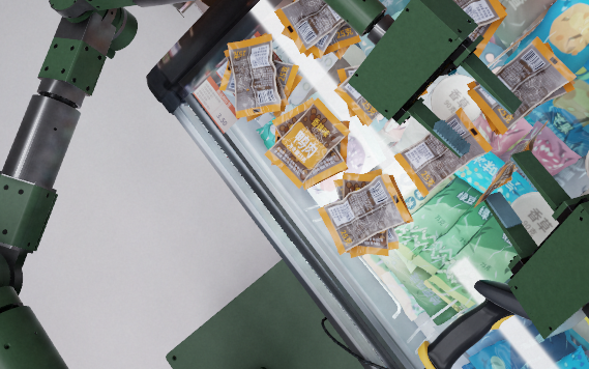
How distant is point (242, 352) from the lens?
5.119 feet

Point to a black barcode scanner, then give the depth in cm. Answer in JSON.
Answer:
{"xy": [500, 295], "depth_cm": 81.2}

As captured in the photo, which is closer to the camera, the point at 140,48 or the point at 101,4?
the point at 101,4

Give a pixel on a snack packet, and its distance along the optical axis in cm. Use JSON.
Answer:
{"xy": [383, 207], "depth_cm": 88.9}

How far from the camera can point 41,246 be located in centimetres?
203.8

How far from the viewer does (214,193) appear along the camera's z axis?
1.865m

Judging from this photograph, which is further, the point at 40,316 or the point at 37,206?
the point at 40,316

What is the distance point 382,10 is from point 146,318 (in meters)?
1.448

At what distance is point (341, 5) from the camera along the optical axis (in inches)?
28.60

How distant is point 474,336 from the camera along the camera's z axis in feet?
2.759

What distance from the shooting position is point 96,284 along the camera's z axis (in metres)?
1.975

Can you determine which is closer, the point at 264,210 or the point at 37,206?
the point at 37,206

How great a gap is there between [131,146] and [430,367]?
133.7 centimetres

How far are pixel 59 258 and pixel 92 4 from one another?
53.68 inches

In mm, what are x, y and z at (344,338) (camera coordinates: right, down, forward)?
(74, 228, 944)

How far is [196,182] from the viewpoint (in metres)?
1.883

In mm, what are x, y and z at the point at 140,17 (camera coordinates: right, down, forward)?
(-474, -514, 1953)

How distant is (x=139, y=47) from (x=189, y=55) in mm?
1012

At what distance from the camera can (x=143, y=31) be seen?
194.8cm
